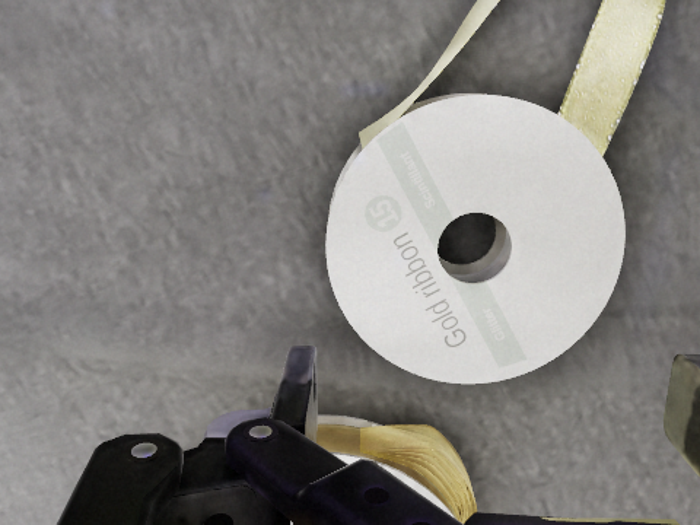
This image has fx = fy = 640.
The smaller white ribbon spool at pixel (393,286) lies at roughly 18.0 centimetres from the camera.
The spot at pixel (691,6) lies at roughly 17.7 centimetres from the camera.
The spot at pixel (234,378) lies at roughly 21.1 centimetres from the camera.
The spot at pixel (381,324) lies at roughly 18.4 centimetres from the camera.
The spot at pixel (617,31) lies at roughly 17.2 centimetres from the camera.
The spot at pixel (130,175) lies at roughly 19.4 centimetres from the camera.
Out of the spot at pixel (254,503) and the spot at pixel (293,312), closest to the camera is the spot at pixel (254,503).
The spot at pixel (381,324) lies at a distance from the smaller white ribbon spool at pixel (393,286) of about 1.2 centimetres.
